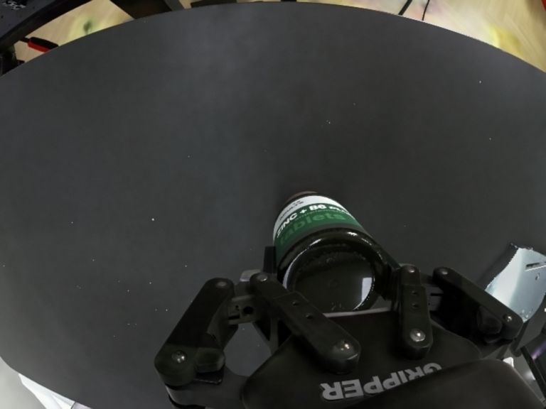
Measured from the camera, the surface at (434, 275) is 4.4 inches away.
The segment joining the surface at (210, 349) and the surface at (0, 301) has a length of 23.6 inches.
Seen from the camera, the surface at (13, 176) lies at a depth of 8.9 inches.
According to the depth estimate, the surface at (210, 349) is 2.8 inches from the camera.
